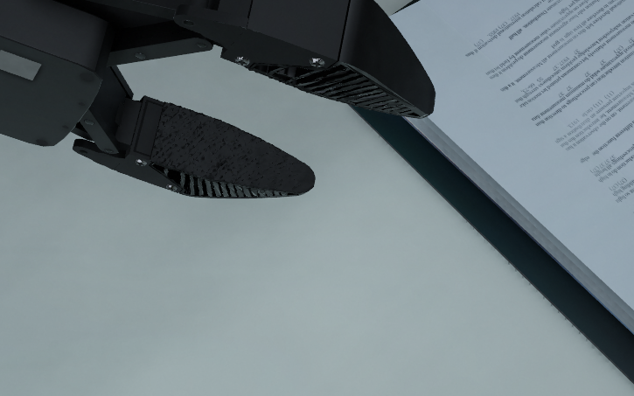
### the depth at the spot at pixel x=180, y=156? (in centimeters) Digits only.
44.3

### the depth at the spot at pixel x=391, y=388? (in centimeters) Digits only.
54.1

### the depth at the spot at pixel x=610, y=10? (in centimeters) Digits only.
62.9

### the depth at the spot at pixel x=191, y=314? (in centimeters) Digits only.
56.6

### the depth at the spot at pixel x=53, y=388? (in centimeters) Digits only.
55.0

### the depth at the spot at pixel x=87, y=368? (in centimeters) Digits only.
55.4

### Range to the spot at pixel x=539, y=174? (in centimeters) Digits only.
57.5

